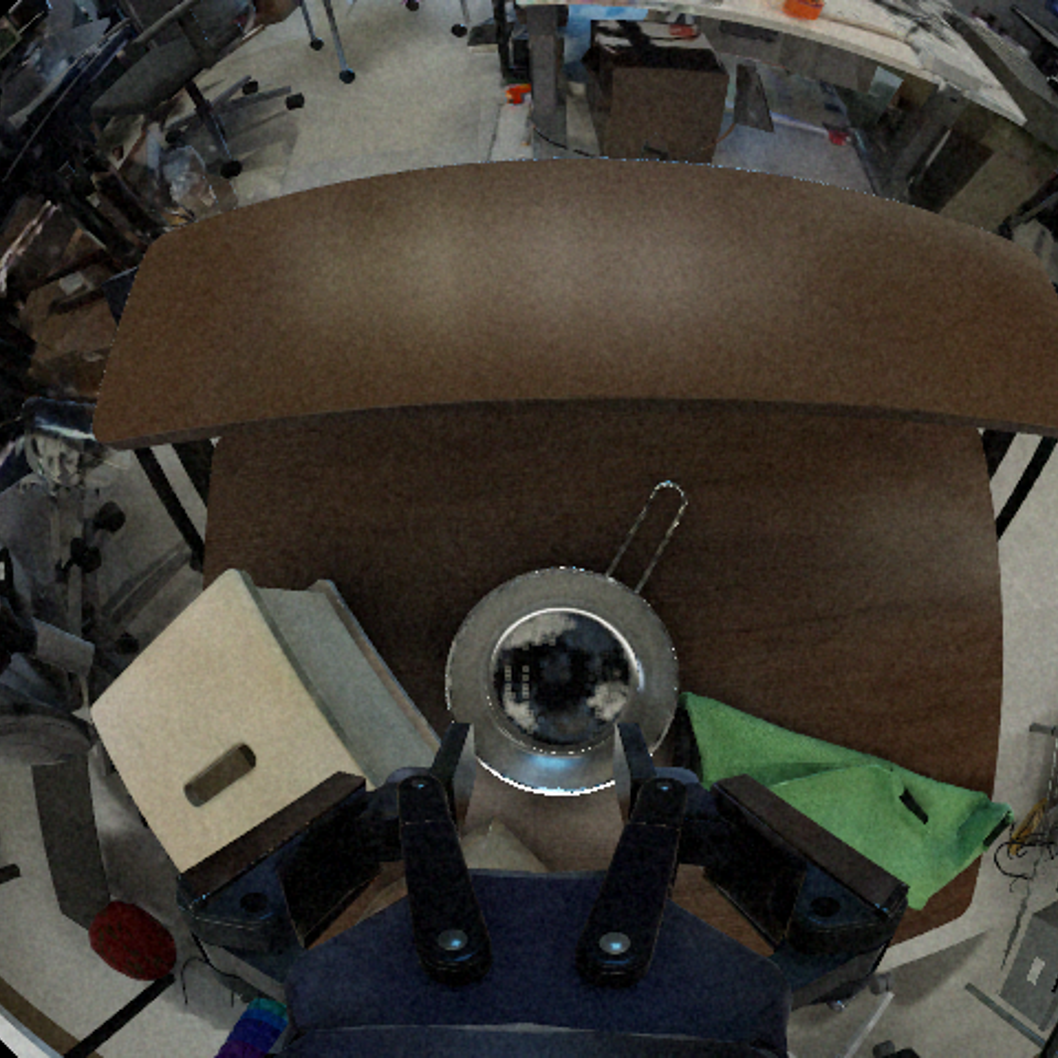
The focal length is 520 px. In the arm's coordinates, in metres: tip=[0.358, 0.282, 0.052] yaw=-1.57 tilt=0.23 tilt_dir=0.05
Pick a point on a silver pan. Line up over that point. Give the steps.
Silver pan: at (618, 657)
Spot straight below the gripper: (551, 685)
Offset right in the picture: about 0.042 m
Offset up in the picture: about 0.017 m
Picture right, in the arm's axes = (cos(yaw), sin(yaw)) = (cos(-1.57), sin(-1.57)) = (0.001, -1.000)
Picture up, in the arm's axes = (-sin(yaw), cos(yaw)) = (1.000, 0.001)
Move = offset right * picture right + offset up * picture up = 0.042 * (0.001, -1.000) + 0.017 * (1.000, 0.001) = (0.017, -0.042) m
New position = tip + move = (0.358, 0.282) + (0.017, -0.042) = (0.375, 0.240) m
Length of the move = sqrt(0.017^2 + (-0.042)^2) = 0.045 m
Lined up already (within 0.02 m)? 0.045 >= 0.02, so no
